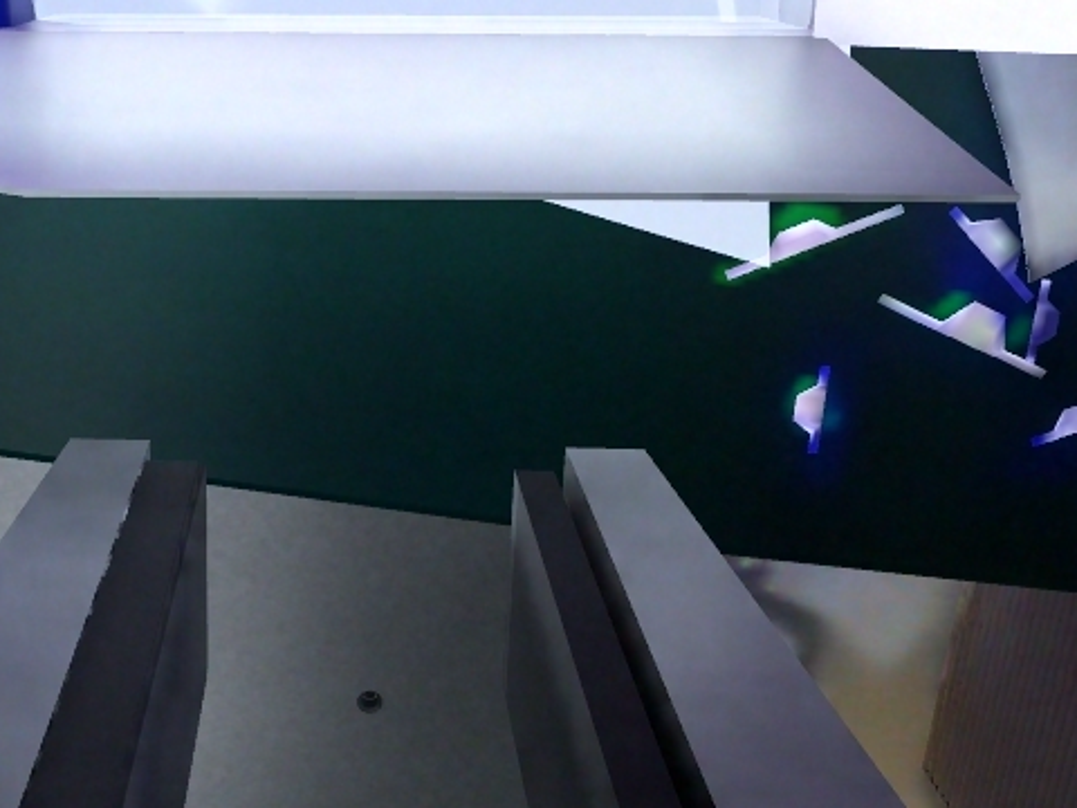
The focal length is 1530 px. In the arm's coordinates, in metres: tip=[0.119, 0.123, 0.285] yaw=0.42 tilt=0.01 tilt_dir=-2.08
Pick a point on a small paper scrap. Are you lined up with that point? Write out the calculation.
Small paper scrap: at (1046, 319)
Spot straight below the gripper: (357, 57)
Offset right in the image ≈ 0.159 m
Offset up in the image ≈ -0.054 m
Image right, in the arm's axes = (cos(yaw), sin(yaw)) = (cos(0.42), sin(0.42)) = (0.913, 0.408)
Image up, in the arm's axes = (-sin(yaw), cos(yaw)) = (-0.408, 0.913)
Move = offset right × image right + offset up × image up = 0.159 × (0.913, 0.408) + (-0.054) × (-0.408, 0.913) = (0.167, 0.016) m
Goal = tip + move = (0.119, 0.123) + (0.167, 0.016) = (0.286, 0.139) m
Length of the move = √(0.167² + 0.016²) = 0.168 m
Lined up (within 0.02 m)? 0.168 ≥ 0.02, so no
